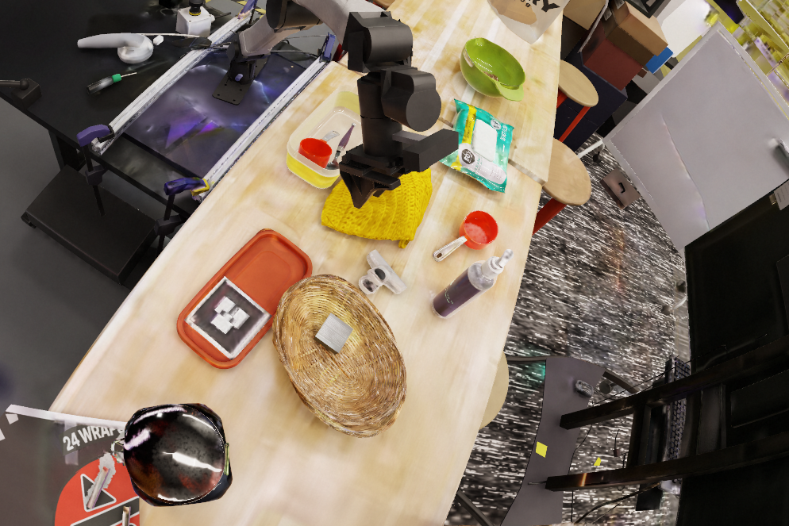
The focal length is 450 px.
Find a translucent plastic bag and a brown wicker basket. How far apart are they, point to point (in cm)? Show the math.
Translucent plastic bag: at (529, 13), depth ≈ 133.7 cm
Brown wicker basket: at (356, 395), depth ≈ 64.2 cm
Offset across the image ≈ 114.9 cm
Depth offset = 133.7 − 64.2 = 69.5 cm
Straight-line distance = √(offset across the image² + depth offset²) = √(114.9² + 69.5²) = 134.3 cm
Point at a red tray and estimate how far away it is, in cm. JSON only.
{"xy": [213, 313], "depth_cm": 64.5}
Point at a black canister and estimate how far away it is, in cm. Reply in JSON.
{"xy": [155, 458], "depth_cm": 37.8}
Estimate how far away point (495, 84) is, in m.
1.051
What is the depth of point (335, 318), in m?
0.666
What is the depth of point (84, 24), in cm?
96.1
